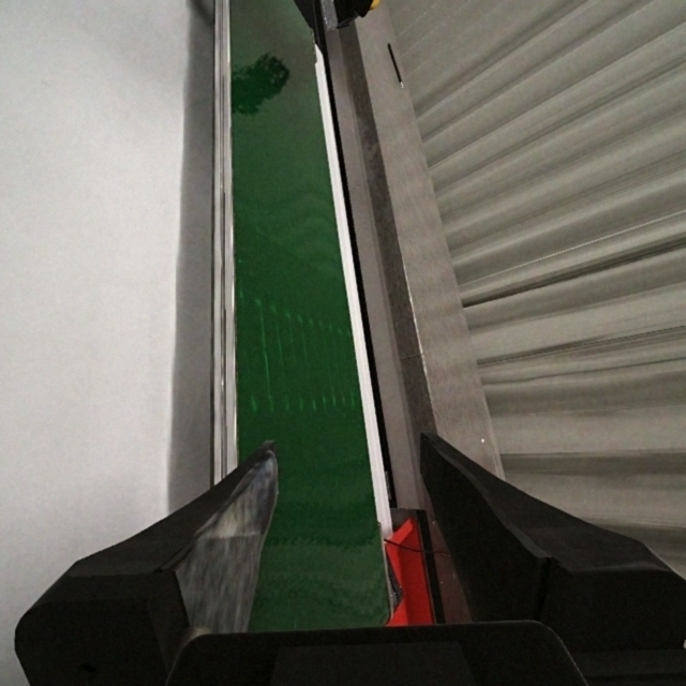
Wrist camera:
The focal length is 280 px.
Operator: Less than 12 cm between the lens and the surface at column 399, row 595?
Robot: no
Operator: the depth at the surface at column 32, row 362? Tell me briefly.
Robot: It's 14.6 cm away.
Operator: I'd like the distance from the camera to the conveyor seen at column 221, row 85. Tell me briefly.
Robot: It's roughly 24.2 cm from the lens.
